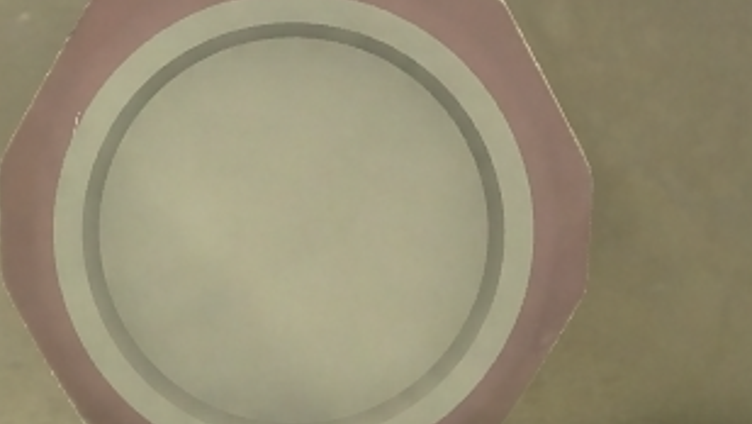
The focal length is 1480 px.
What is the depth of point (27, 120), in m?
0.169
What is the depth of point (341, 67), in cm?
16.4
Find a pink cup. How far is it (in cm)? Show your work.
Pixel: (278, 144)
Endpoints: (56, 58), (505, 420)
Size in the image = sqrt((505 - 56)^2 + (420 - 58)^2) = 577 px
Physical size ≈ 6.6 cm
Depth = focal length * physical size / size in the image = 1480 * 6.6 / 577 = 16.9 cm
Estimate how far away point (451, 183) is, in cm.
16.7
